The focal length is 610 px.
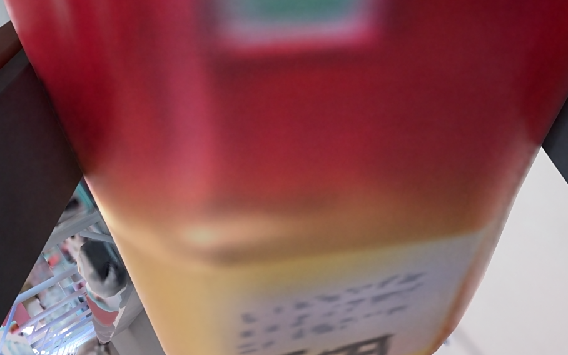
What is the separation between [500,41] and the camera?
0.204 feet

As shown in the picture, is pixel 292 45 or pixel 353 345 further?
pixel 353 345

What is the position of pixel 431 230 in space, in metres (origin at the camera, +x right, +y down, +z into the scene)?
(0.022, 0.008, 0.091)

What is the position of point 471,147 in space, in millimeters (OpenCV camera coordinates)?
(23, -4, 76)

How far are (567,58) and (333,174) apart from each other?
3.0cm

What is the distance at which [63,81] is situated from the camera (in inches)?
2.60

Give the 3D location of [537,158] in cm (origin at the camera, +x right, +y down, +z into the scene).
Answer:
(17.7, -1.3, 42.8)

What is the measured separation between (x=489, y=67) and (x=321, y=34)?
0.019m

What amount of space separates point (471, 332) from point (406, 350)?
53.2cm

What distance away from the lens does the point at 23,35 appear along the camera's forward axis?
0.065 metres

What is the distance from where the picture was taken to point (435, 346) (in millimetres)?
132

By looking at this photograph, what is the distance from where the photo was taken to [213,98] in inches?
2.56

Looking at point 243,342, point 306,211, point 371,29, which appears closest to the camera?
point 371,29

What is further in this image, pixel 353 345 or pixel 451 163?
pixel 353 345

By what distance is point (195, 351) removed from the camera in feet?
0.373

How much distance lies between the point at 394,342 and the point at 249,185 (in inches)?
2.43

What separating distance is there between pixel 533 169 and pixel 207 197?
1.328 feet

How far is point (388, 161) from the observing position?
0.076m

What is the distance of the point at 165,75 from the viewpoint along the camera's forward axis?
6.2cm

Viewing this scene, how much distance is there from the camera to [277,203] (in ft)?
0.264

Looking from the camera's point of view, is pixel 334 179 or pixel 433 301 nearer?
pixel 334 179

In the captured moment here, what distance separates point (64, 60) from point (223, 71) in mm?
16

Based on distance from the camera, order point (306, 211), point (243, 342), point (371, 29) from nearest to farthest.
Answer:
point (371, 29)
point (306, 211)
point (243, 342)
